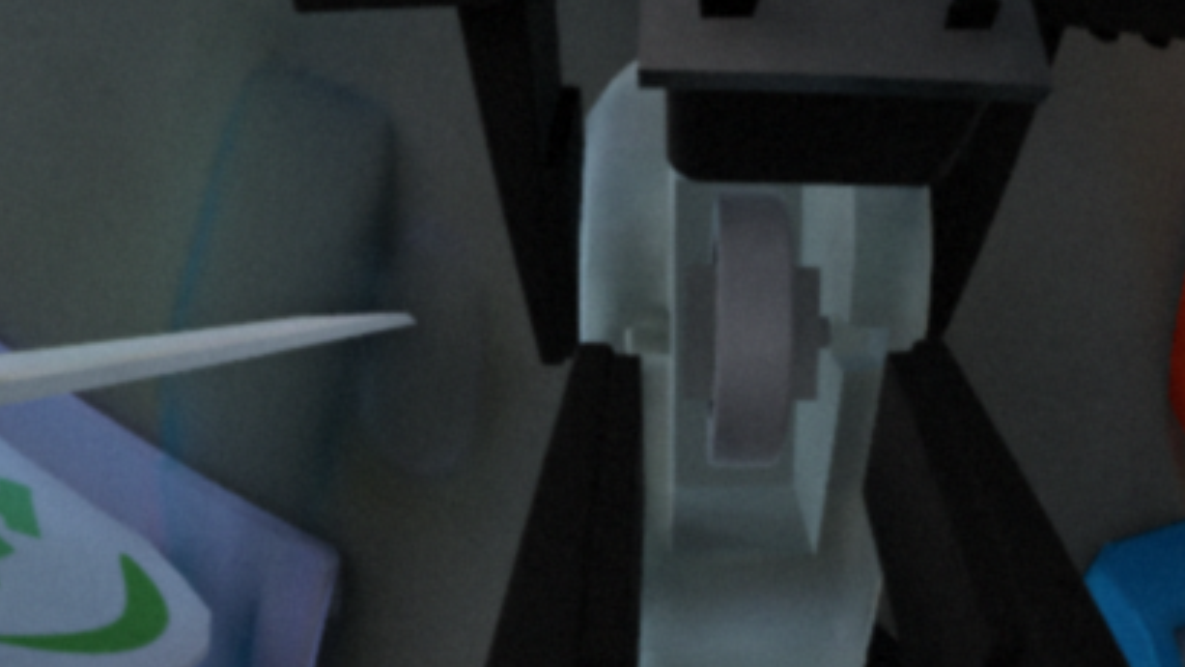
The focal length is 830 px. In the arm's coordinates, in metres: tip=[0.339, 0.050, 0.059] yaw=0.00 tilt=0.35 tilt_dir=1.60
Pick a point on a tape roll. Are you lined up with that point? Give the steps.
Tape roll: at (766, 239)
Spot straight below the gripper: (756, 415)
Gap right in the image ~ 0.002 m
Gap up in the image ~ 0.021 m
Image right, in the arm's axes = (cos(yaw), sin(yaw)) = (cos(0.00), sin(0.00)) = (1.000, 0.000)
Image up, in the arm's axes = (-sin(yaw), cos(yaw)) = (0.000, 1.000)
Move = gap right * image right + gap up * image up = 0.002 * (1.000, 0.000) + 0.021 * (0.000, 1.000) = (0.002, 0.021) m
Goal = tip + move = (0.339, 0.050) + (0.002, 0.021) = (0.341, 0.071) m
Distance to move = sqrt(0.002**2 + 0.021**2) = 0.021 m
Lined up (within 0.02 m)? 0.021 >= 0.02, so no
